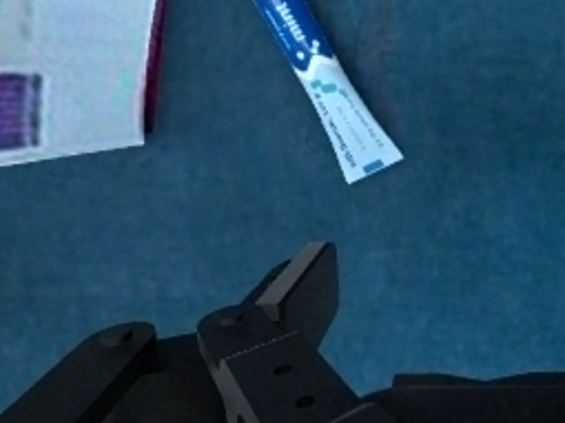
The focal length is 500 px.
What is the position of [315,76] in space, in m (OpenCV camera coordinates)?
(0.030, -0.107, 0.407)

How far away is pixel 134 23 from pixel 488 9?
0.884ft

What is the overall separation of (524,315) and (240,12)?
0.361m

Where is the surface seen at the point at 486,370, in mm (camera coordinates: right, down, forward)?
(192, 154, 459)

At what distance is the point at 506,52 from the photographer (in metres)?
0.366

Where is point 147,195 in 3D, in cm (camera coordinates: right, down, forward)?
(-9.8, -1.8, 51.8)

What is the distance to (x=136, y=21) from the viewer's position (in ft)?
1.432

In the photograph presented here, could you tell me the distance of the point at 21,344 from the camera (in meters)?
0.607

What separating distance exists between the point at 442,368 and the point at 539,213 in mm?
177

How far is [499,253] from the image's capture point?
0.420m

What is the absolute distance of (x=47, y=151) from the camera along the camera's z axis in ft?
1.383

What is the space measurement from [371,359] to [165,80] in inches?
12.02

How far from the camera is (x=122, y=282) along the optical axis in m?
0.553

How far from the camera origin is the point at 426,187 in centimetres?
42.6

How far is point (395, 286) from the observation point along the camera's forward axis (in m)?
0.465

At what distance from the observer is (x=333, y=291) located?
15.1cm
